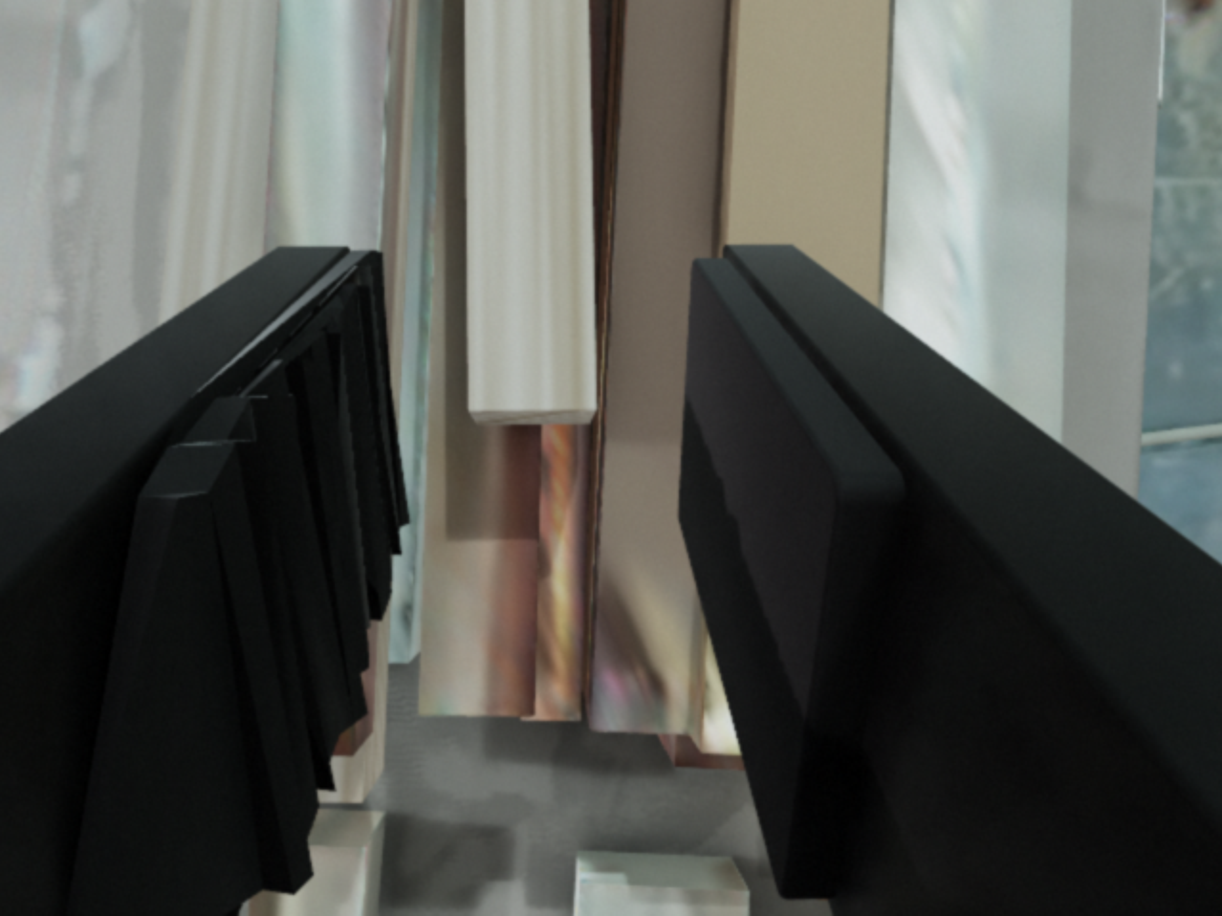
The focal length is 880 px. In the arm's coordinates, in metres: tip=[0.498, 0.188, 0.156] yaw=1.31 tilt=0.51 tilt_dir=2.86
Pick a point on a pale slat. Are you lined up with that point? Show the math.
Pale slat: at (545, 326)
Going straight down, the gripper lands at: (542, 463)
Gap right in the image ≈ 0.002 m
Gap up in the image ≈ 0.021 m
Image right, in the arm's axes = (cos(yaw), sin(yaw)) = (cos(1.31), sin(1.31)) = (0.258, 0.966)
Image up, in the arm's axes = (-sin(yaw), cos(yaw)) = (-0.966, 0.258)
Move = gap right * image right + gap up * image up = 0.002 * (0.258, 0.966) + 0.021 * (-0.966, 0.258) = (-0.020, 0.007) m
Goal = tip + move = (0.498, 0.188) + (-0.020, 0.007) = (0.478, 0.195) m
Length of the move = sqrt((-0.020)^2 + 0.007^2) = 0.021 m
Lined up (within 0.02 m)? 0.021 >= 0.02, so no
